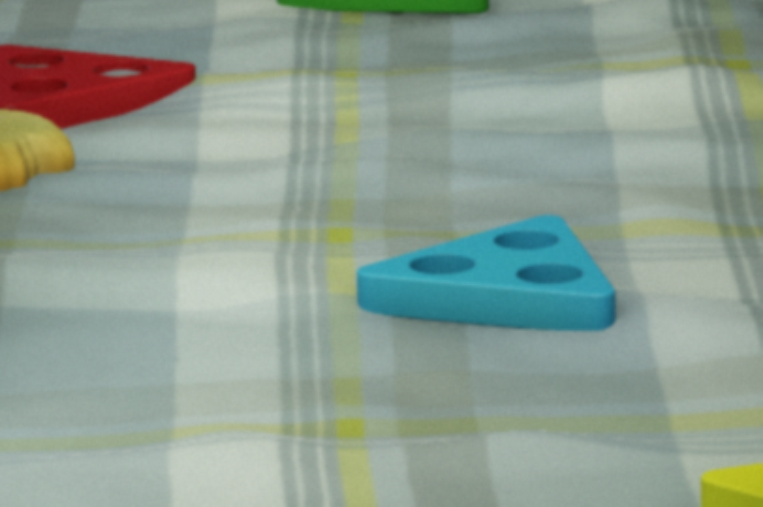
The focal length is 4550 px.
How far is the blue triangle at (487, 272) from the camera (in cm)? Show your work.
Real size ≈ 4.7 cm
Edge pixels: (357, 272), (600, 272)
Size in pixels = 600 − 357 = 243 px
Distance = focal length × real size ÷ size in pixels = 4550 × 4.7 ÷ 243 = 88.0 cm
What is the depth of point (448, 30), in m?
1.079
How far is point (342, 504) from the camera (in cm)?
78.9
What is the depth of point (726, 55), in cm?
104.0
